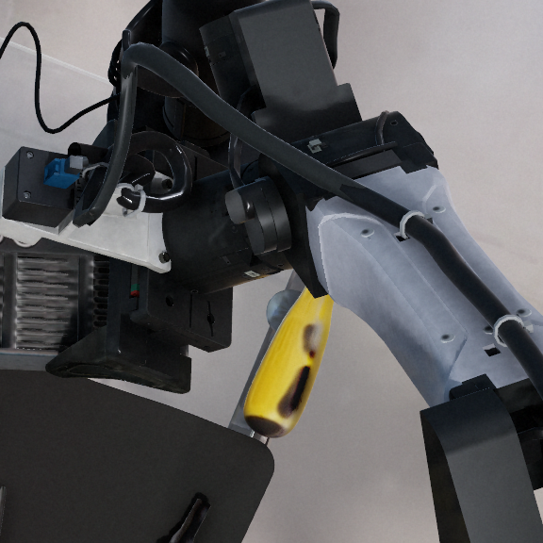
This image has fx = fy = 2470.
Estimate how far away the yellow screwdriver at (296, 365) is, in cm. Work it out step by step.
Real size ~ 3.1 cm
Endpoints: (265, 352), (316, 374)
Apparent size = sqrt((316 - 265)**2 + (374 - 352)**2) = 56 px
Depth = focal length * real size / apparent size = 2470 * 3.1 / 56 = 136.7 cm
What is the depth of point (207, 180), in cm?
123.8
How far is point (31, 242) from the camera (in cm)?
122.9
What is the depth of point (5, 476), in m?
1.384
